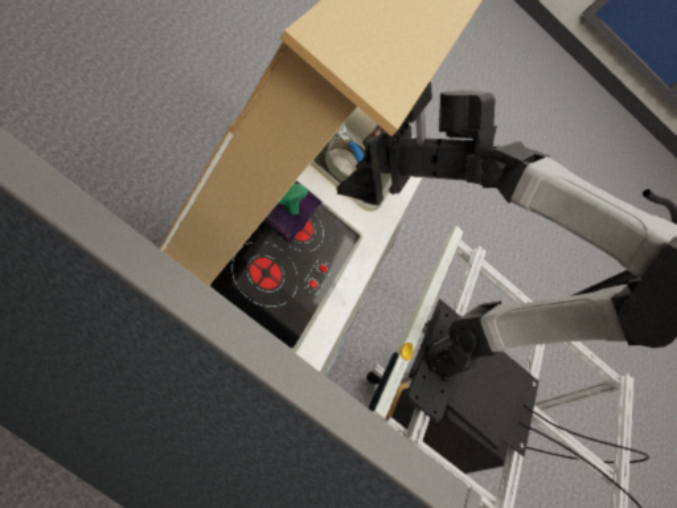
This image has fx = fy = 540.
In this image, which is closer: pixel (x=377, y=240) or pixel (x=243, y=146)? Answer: Going with pixel (x=243, y=146).
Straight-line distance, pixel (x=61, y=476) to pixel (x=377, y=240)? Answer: Somewhere around 81.7 centimetres.
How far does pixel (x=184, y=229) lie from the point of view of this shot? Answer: The depth is 65.6 centimetres.
